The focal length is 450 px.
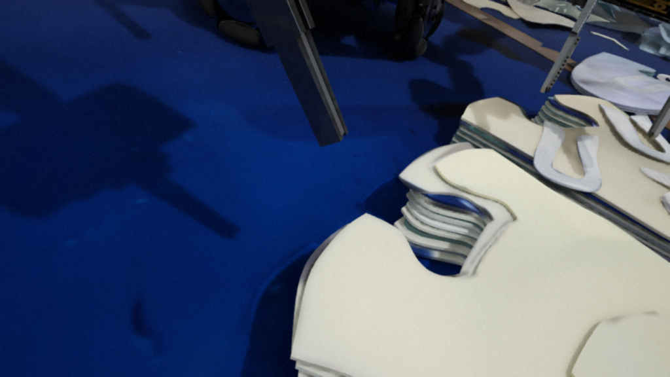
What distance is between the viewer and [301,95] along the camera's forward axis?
225 millimetres

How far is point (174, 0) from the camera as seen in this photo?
2.352 ft

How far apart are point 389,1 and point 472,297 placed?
56.6 centimetres

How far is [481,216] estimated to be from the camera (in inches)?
13.97

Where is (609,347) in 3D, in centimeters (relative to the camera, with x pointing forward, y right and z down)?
(26.0, 15.7, 9.1)

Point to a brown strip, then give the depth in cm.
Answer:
(526,39), 99.1 cm

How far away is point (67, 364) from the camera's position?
24.2 cm

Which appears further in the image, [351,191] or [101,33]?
[101,33]

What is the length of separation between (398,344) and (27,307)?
0.700 ft

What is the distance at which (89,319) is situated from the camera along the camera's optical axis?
0.265 meters

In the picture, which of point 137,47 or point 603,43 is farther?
point 603,43

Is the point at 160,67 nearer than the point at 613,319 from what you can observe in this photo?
No

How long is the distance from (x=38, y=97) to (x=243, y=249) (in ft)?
0.884

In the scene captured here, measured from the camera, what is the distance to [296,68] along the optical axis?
8.59 inches

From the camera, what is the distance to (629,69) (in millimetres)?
918

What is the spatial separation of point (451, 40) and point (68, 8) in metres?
0.640

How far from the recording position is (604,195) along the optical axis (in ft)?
1.374

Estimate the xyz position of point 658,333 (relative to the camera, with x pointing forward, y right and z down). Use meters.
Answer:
(0.277, 0.198, 0.089)
